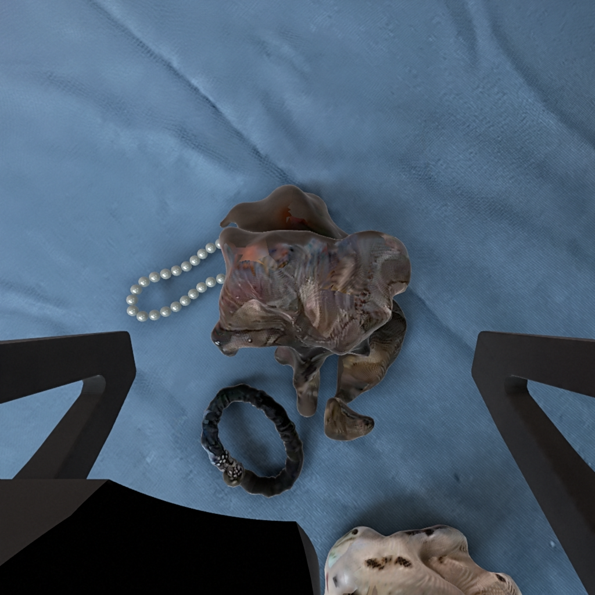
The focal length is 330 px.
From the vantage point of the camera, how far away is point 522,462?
0.08 m

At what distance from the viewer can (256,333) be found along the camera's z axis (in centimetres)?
14.1

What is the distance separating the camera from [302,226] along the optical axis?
0.16 meters

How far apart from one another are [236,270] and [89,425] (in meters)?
0.07

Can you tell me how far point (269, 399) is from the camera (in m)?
0.17

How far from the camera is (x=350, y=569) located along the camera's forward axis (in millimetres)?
149

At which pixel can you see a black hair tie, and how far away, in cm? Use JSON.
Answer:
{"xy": [261, 399], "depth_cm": 17.2}

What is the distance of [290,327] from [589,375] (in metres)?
0.09

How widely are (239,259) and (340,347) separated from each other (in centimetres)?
5.2

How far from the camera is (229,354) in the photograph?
14.9cm

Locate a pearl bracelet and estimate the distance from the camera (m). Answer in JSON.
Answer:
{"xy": [154, 315], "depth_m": 0.177}

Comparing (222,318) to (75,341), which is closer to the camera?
(75,341)

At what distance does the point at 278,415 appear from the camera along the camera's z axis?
167mm

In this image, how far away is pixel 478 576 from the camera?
0.474 feet

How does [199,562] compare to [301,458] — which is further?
[301,458]

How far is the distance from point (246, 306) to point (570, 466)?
4.18 inches

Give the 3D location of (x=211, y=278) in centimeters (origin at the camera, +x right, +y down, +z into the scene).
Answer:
(-4.8, -1.0, 18.4)

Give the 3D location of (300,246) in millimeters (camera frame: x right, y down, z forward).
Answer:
(1, -20, 128)

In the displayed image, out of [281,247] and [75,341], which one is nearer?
[75,341]
